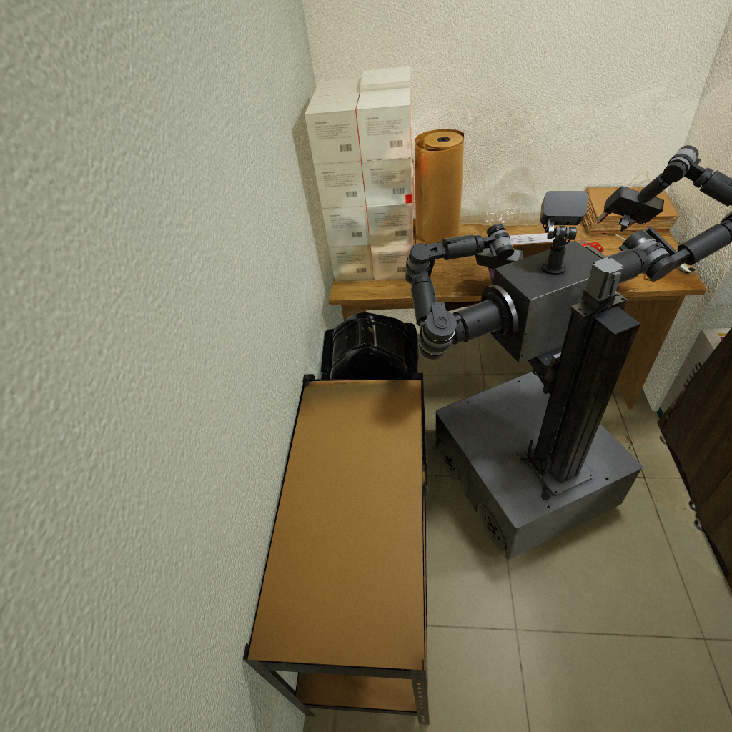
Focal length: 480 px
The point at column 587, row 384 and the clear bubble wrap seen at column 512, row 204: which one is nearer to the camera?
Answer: the point at column 587, row 384
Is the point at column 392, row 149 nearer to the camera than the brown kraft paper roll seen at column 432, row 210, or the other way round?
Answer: the point at column 392, row 149
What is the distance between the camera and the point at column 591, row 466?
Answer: 1.76 metres
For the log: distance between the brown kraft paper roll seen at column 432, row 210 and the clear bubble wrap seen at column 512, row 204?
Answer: 0.38 metres
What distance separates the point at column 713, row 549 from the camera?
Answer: 1.79 metres
